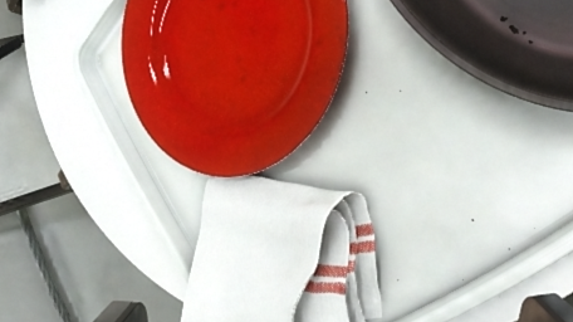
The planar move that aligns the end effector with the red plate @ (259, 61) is 0.047 m to the left and 0.075 m up.
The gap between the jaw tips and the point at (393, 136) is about 0.257 m.
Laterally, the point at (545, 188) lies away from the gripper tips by 0.168 m to the right.
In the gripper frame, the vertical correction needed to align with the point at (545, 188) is 0.016 m down.
